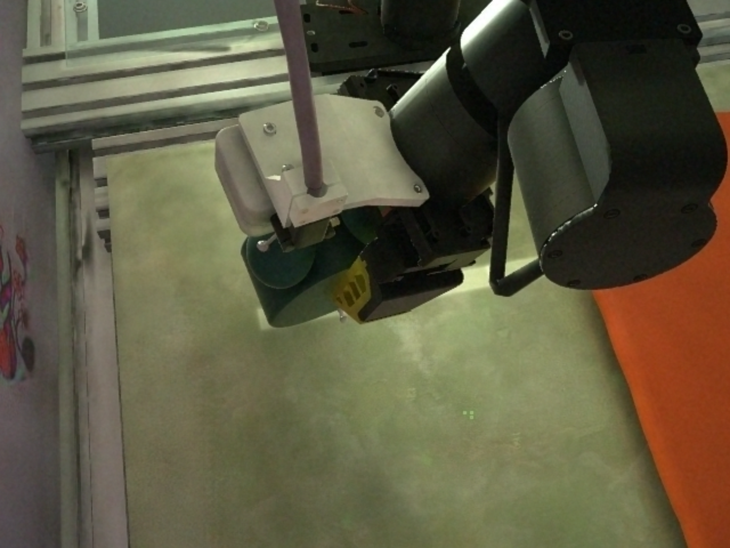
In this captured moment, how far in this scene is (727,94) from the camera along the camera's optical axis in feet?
1.910

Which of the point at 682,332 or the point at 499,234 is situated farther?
the point at 682,332

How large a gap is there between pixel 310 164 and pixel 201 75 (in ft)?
1.224

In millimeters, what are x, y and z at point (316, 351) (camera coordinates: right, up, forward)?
(-31, -49, 456)

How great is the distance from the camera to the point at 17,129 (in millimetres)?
538

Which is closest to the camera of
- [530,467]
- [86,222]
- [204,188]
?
[530,467]

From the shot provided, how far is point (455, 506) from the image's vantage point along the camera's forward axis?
0.409 metres

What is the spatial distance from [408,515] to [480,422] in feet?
0.232

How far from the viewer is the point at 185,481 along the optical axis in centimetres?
41.2

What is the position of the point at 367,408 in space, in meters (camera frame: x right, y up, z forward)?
(0.002, -0.081, 0.437)

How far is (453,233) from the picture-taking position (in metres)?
0.329

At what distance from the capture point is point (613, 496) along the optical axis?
414 mm

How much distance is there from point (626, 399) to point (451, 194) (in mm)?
208

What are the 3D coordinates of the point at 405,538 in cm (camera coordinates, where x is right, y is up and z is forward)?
(2.2, -14.6, 39.9)

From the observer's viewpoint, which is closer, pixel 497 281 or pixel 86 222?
pixel 497 281

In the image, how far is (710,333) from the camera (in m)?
0.455

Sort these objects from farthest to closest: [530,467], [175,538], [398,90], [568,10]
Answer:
[530,467] → [175,538] → [398,90] → [568,10]

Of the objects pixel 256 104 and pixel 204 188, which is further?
pixel 256 104

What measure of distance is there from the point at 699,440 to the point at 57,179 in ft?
1.649

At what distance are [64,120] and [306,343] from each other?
0.878ft

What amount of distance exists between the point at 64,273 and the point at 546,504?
1.233 ft

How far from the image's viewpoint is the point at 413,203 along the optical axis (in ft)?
1.020

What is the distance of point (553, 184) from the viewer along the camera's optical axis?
0.232m
